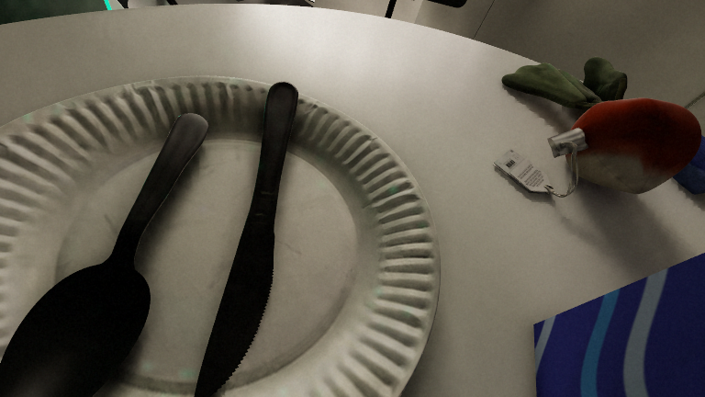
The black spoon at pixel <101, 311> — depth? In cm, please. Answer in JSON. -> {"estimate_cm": 13.0}
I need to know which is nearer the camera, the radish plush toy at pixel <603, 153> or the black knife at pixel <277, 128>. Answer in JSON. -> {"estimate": "black knife"}
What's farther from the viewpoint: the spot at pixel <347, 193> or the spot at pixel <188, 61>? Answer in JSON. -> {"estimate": "spot at pixel <188, 61>"}
